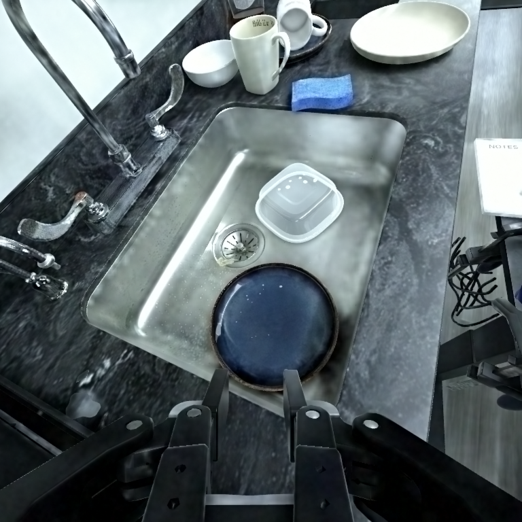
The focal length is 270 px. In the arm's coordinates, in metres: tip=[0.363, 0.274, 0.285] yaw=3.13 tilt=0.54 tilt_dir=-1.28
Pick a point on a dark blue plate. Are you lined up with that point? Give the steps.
Dark blue plate: pixel (268, 333)
Spot straight below the gripper: (295, 400)
Error right in the image ≈ -0.039 m
Error up in the image ≈ 0.105 m
Image right, in the arm's axes = (cos(yaw), sin(yaw)) = (cos(3.13), sin(3.13)) = (-1.000, 0.012)
Image up, in the arm's axes = (-sin(yaw), cos(yaw)) = (-0.012, -1.000)
Move = error right × image right + error up × image up = -0.039 × (-1.000, 0.012) + 0.105 × (-0.012, -1.000) = (0.038, -0.105) m
Target = tip + move = (0.363, 0.274) + (0.038, -0.105) = (0.401, 0.169) m
Distance to move = √(0.038² + (-0.105)²) = 0.112 m
Lined up (within 0.02 m)? 0.112 ≥ 0.02, so no
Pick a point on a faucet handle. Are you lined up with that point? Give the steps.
Faucet handle: pixel (56, 230)
Spot straight below the gripper: (295, 400)
Error right in the image ≈ -0.325 m
Error up in the image ≈ 0.220 m
Image right, in the arm's axes = (cos(yaw), sin(yaw)) = (cos(3.13), sin(3.13)) = (-1.000, 0.012)
Image up, in the arm's axes = (-sin(yaw), cos(yaw)) = (-0.012, -1.000)
Move = error right × image right + error up × image up = -0.325 × (-1.000, 0.012) + 0.220 × (-0.012, -1.000) = (0.322, -0.224) m
Target = tip + move = (0.363, 0.274) + (0.322, -0.224) = (0.685, 0.050) m
Distance to move = √(0.322² + (-0.224)²) = 0.392 m
Lined up (within 0.02 m)? 0.392 ≥ 0.02, so no
